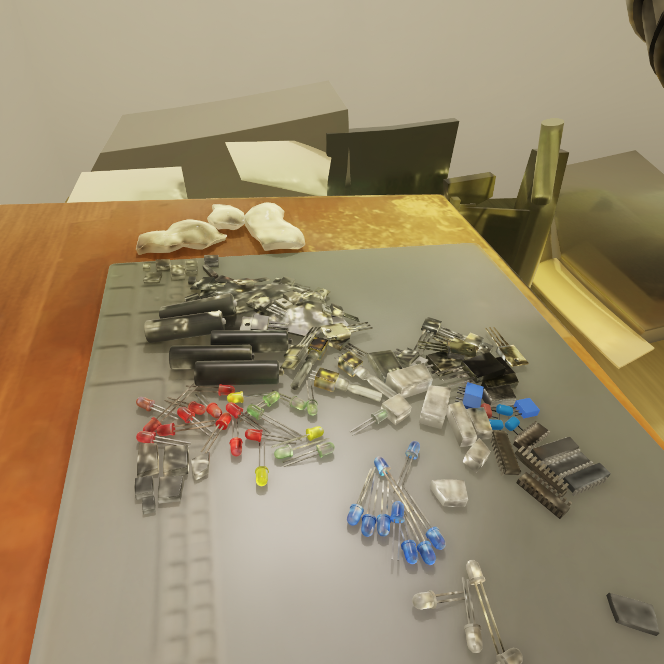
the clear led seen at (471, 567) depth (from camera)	19.7 centimeters
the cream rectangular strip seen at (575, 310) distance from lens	124.5 centimeters
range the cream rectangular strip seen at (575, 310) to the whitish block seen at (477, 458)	115.5 centimeters
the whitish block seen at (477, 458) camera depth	23.8 centimeters
